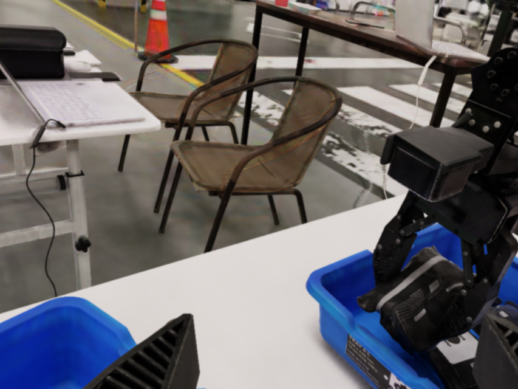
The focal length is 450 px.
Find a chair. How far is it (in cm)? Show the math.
Position in the image: (257, 168)
Opposite edges: (175, 141), (302, 178)
Size in pixels = √((302 − 175)² + (178 − 141)²) = 132 px
Actual size ≈ 53.0 cm
Distance = focal length × actual size / size in pixels = 450 × 53.0 / 132 = 180.7 cm
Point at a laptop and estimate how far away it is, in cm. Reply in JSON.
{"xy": [415, 26], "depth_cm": 146.3}
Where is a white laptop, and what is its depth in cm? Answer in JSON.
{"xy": [77, 103], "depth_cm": 117.6}
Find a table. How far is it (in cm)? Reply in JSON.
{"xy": [82, 264], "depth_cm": 130.9}
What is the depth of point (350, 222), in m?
0.770
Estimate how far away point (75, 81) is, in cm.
136.8
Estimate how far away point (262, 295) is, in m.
0.563
